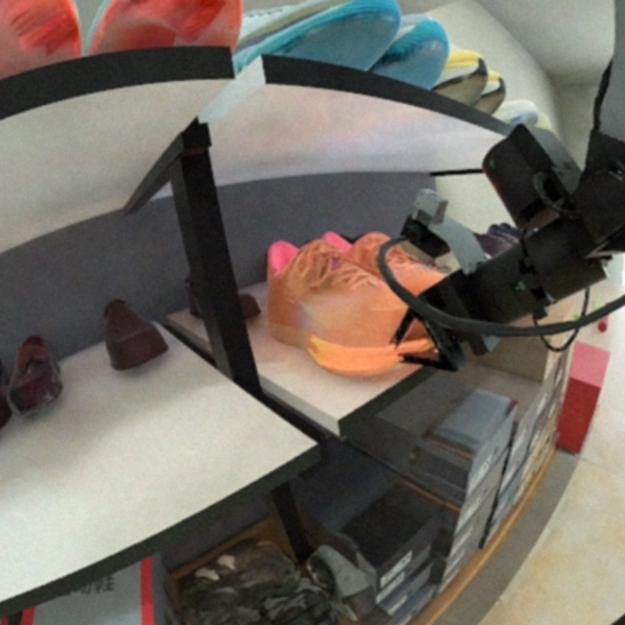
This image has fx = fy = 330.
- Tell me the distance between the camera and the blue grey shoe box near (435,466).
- 0.544m
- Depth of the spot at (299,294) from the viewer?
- 0.401m
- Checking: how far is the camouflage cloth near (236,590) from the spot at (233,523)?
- 0.688m
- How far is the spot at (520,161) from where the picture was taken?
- 0.203m
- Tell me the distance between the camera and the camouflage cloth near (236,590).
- 0.352m
